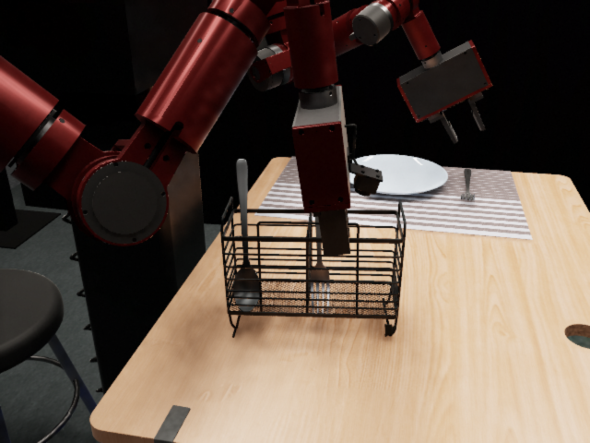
Question: Assess if the stool @ (20,332) is at a larger distance from the camera than the spoon @ (241,165).
Answer: yes

Question: Pick the nearer of the point at (367,53) and the black wire cutlery basket @ (390,327).
Answer: the black wire cutlery basket @ (390,327)

Question: Q: distance between the stool @ (20,332) and the black wire cutlery basket @ (390,327) (centimeters)? Round it.
Answer: 72 cm

Question: If you measured from the camera, would the point at (88,57) or the point at (147,183) be closer?
Answer: the point at (147,183)

Question: Tell me how far into the scene the point at (351,143) sits, measured from the camera. [centimeters] Round it.
Answer: 221 cm

Question: Is the point at (78,208) at less than 20 cm from the camera?
Answer: no

